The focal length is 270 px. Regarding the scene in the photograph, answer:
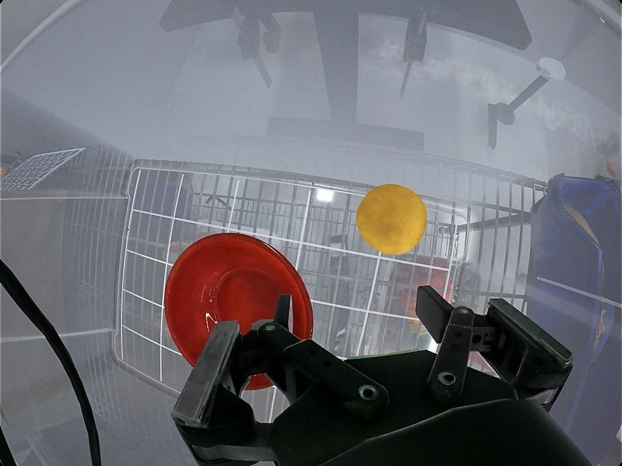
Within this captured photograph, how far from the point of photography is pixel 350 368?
7.8 centimetres

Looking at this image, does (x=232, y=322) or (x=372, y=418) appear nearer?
(x=372, y=418)

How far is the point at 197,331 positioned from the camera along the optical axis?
0.882 feet

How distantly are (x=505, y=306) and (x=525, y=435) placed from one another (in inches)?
3.76

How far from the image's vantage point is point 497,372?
3.72 inches

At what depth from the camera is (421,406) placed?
0.064 meters

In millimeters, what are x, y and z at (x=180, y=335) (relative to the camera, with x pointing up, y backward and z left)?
(-111, -250, 141)

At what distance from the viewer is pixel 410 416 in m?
0.060

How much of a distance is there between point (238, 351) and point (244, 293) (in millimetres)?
190

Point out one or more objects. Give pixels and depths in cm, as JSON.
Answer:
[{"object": "yellow ball", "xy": [381, 218], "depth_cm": 21.6}]

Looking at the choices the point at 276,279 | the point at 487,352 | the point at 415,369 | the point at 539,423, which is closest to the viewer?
the point at 539,423

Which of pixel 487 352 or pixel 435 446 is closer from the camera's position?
pixel 435 446

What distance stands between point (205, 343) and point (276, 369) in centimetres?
19.7

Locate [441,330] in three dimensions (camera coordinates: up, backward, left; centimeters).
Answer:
(-5.2, -12.3, -6.9)

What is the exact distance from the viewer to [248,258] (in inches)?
10.86

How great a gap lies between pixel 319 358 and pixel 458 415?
5.6 centimetres

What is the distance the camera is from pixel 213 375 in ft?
0.241

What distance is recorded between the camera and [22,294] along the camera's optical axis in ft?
0.147
